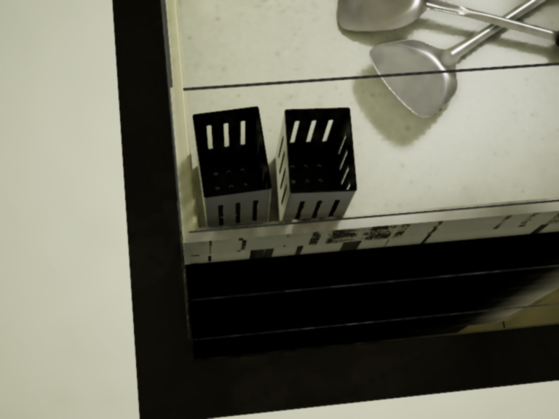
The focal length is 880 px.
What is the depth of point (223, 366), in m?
1.626
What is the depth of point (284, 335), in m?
1.465
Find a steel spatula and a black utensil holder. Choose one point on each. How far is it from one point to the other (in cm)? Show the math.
Steel spatula: at (398, 11), depth ≈ 96.3 cm
Black utensil holder: at (248, 156), depth ≈ 91.6 cm
Offset across the image ≈ 22.9 cm
Depth offset = 96.3 − 91.6 = 4.7 cm
Total distance = √(offset across the image² + depth offset²) = √(22.9² + 4.7²) = 23.4 cm
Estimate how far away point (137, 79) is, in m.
1.785
